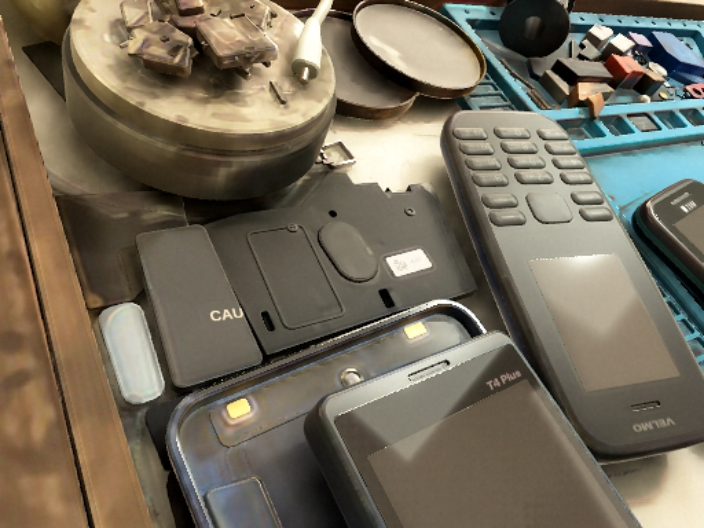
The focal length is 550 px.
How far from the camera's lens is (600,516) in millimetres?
104

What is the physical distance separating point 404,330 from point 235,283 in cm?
4.0

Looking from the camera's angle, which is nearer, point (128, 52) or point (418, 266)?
point (128, 52)

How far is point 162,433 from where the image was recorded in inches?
4.02

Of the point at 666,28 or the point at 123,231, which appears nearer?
the point at 123,231

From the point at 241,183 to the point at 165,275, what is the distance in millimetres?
28

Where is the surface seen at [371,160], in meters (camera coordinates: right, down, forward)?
(0.006, -0.032, 0.170)

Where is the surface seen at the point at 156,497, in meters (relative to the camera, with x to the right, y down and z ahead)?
(-0.035, 0.041, 0.098)

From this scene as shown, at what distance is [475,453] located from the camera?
101 millimetres

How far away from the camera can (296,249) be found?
135 mm

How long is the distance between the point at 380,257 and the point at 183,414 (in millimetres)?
64

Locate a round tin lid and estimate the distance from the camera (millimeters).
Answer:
(384,25), 204 millimeters

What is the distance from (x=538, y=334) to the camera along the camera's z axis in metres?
0.133

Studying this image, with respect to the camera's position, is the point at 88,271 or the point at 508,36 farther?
the point at 508,36

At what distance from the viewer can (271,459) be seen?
0.338 feet

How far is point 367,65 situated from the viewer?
0.193m

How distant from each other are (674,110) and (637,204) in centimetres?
7.5

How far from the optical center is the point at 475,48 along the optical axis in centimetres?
21.2

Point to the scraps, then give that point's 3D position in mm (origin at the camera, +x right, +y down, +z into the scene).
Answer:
(172, 54), at (-38, -44, 117)
